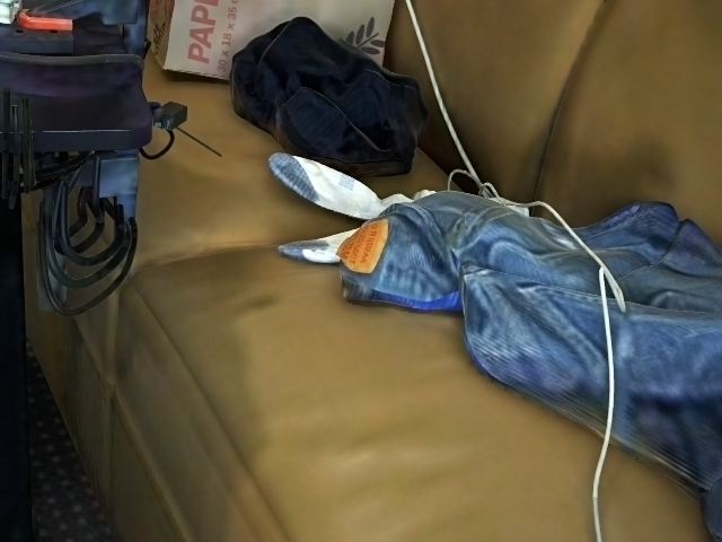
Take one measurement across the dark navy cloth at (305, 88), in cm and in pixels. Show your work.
Actual size ~ 25.6 cm
Edge pixels: (239, 51), (415, 152)
Size in the image = sqrt((415 - 239)**2 + (152 - 51)**2) = 203 px
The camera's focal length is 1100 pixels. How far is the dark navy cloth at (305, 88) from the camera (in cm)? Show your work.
Distance = focal length * actual size / size in the image = 1100 * 25.6 / 203 = 138.7 cm
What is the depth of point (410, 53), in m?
1.531
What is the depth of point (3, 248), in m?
1.049
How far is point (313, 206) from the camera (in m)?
1.314
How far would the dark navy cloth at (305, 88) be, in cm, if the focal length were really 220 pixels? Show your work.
Distance = focal length * actual size / size in the image = 220 * 25.6 / 203 = 27.7 cm
